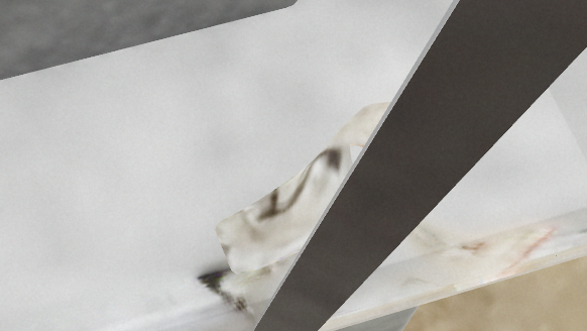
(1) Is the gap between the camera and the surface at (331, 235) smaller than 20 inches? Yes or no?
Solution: Yes.
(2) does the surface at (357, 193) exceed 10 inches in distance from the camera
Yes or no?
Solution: No.
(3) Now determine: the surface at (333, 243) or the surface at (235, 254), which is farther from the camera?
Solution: surface at (235, 254)
